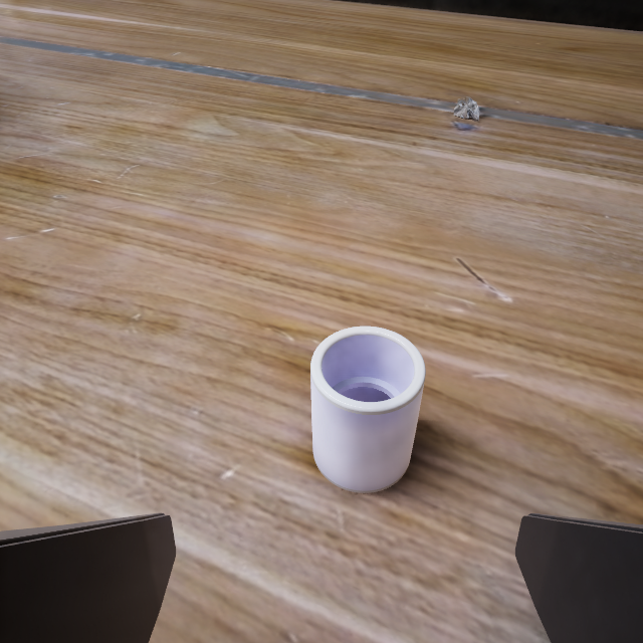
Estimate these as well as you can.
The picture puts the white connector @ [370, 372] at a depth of 183 millimeters.
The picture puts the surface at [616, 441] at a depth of 192 millimeters.
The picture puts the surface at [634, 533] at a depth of 76 millimeters.
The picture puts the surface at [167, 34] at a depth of 550 millimeters.
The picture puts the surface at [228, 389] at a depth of 211 millimeters.
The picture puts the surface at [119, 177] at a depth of 334 millimeters.
